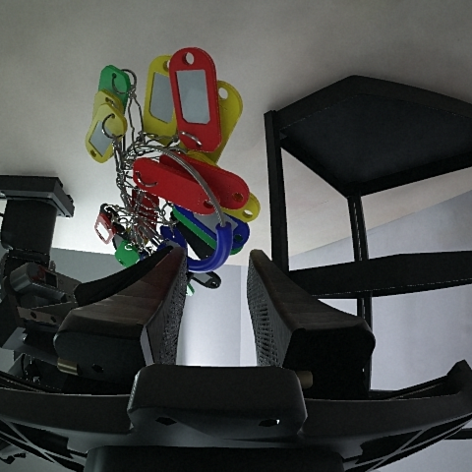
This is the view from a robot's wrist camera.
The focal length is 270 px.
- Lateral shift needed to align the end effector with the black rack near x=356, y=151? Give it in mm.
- Right by 167 millimeters.
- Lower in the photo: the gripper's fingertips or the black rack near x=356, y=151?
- The gripper's fingertips.
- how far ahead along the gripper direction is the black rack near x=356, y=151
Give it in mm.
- About 203 millimeters.
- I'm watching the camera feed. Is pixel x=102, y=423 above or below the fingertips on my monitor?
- Below.
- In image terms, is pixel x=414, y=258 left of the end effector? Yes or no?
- No.
